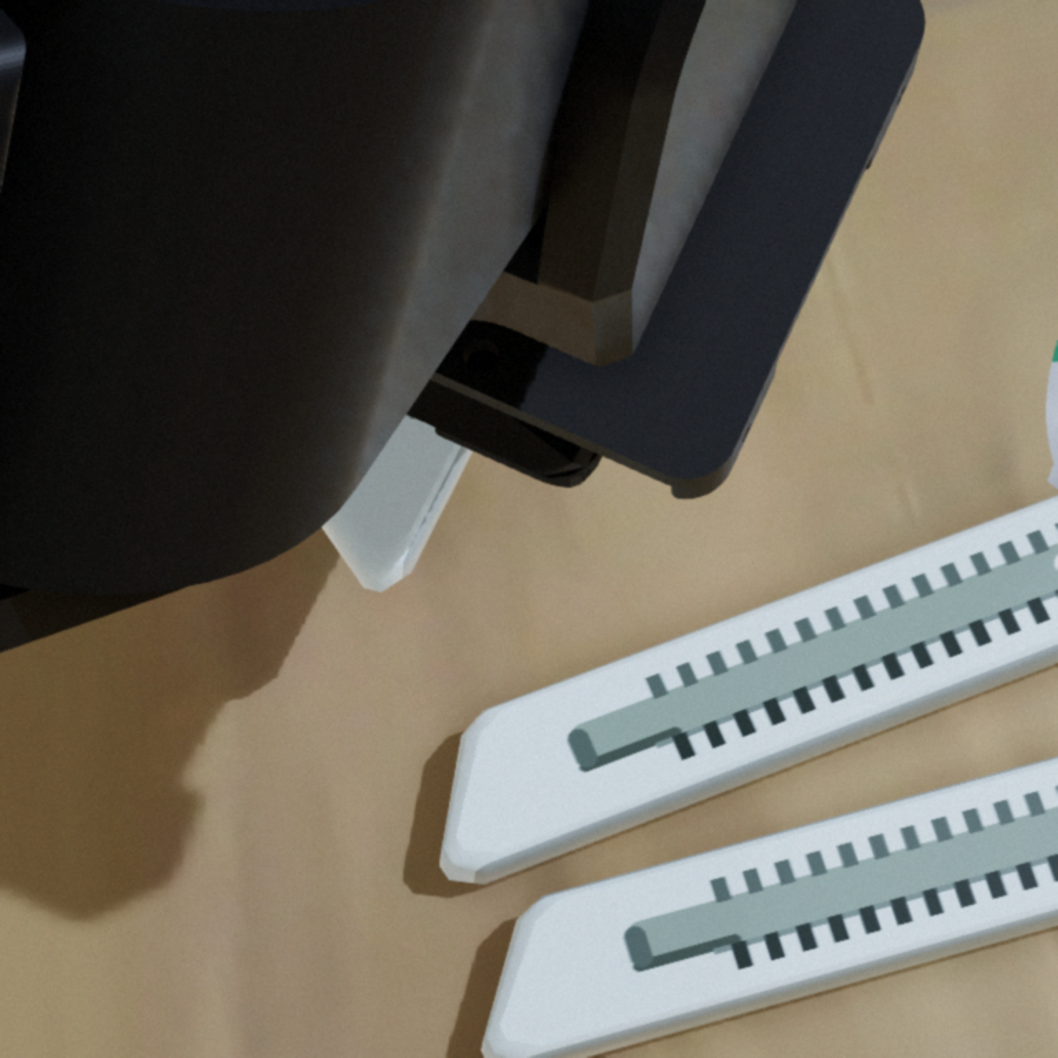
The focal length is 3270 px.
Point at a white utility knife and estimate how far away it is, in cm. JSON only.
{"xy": [783, 671], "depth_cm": 48.1}
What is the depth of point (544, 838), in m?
0.470
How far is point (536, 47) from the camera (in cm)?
26.8
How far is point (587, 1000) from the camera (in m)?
0.461
